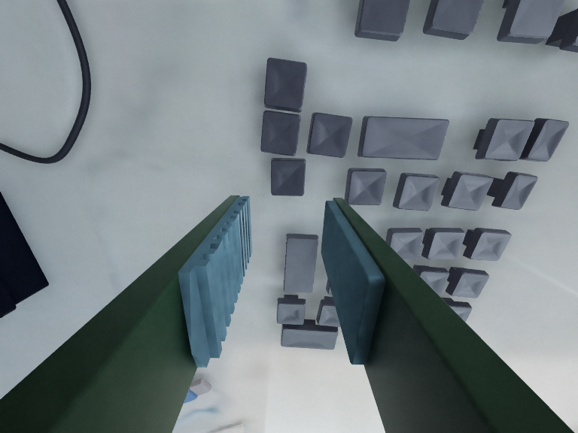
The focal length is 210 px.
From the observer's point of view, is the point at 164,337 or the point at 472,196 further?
the point at 472,196

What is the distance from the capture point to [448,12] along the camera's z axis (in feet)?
0.238

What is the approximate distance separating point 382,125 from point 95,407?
10.3 cm

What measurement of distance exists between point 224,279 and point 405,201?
0.087 meters

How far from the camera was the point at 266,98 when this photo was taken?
0.268 ft

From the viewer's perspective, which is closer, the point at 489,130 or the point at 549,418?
the point at 549,418

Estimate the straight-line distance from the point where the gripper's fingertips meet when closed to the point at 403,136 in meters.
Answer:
0.062

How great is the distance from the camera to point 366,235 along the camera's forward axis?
0.049 meters

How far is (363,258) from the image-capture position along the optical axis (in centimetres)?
4.1

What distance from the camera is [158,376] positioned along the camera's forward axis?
30 millimetres

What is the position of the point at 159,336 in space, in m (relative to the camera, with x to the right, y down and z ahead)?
(-0.019, 0.017, 0.030)

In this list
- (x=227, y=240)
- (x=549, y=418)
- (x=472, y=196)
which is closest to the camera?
(x=549, y=418)

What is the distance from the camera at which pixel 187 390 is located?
0.039 metres

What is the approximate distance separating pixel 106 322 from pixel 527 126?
5.63 inches

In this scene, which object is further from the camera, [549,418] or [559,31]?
[559,31]

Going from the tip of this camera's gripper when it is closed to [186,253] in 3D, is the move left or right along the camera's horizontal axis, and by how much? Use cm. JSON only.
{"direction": "left", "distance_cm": 1.9}

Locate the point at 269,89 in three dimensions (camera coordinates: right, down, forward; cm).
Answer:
(-0.7, -4.9, 8.1)

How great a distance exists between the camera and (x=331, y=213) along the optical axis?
0.067 meters

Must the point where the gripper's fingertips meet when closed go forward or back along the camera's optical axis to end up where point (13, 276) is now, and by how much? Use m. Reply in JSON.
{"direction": "forward", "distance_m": 0.030}

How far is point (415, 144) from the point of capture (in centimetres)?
8.9

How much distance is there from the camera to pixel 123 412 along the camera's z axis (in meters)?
0.024

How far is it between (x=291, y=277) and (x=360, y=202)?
0.173ft

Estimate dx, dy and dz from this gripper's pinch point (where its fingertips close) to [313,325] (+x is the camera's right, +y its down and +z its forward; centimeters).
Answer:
(1.6, 6.3, 4.7)

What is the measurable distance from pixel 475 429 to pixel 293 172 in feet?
0.278

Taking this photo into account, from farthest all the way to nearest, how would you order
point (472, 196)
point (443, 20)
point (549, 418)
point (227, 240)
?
1. point (472, 196)
2. point (443, 20)
3. point (227, 240)
4. point (549, 418)

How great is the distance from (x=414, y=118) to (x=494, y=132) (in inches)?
1.35

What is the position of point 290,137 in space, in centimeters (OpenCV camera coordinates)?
(0.1, -3.3, 8.7)
